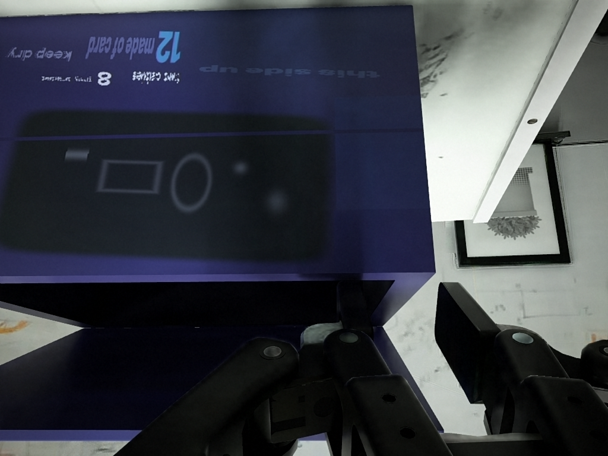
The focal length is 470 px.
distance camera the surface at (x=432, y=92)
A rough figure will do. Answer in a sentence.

Seen from the camera, the surface at (x=432, y=92) lies at a depth of 9 inches.

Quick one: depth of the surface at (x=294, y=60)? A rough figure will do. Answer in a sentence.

The range from the camera to the surface at (x=294, y=60) is 7 inches.

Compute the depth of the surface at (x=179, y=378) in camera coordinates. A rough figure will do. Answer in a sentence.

The surface at (x=179, y=378) is at a depth of 7 inches.

